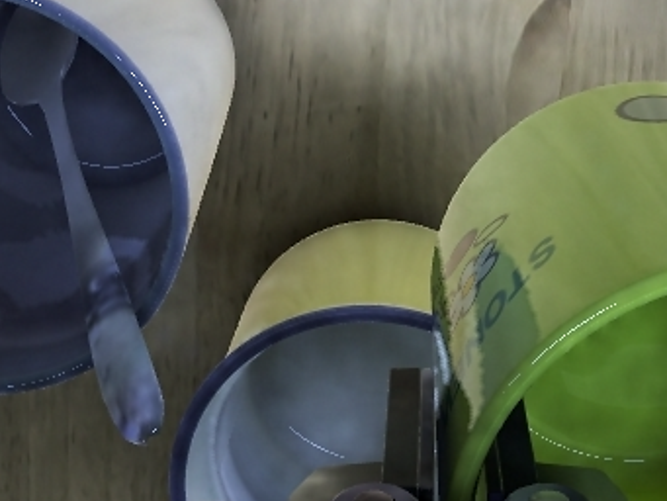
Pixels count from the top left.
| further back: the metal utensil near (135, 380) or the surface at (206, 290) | the surface at (206, 290) |
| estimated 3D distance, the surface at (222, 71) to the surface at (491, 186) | 11.8 cm |
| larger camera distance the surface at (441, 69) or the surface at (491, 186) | the surface at (441, 69) |
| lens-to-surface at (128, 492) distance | 42.3 cm |
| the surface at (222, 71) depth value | 33.2 cm |
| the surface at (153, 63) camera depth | 25.9 cm |
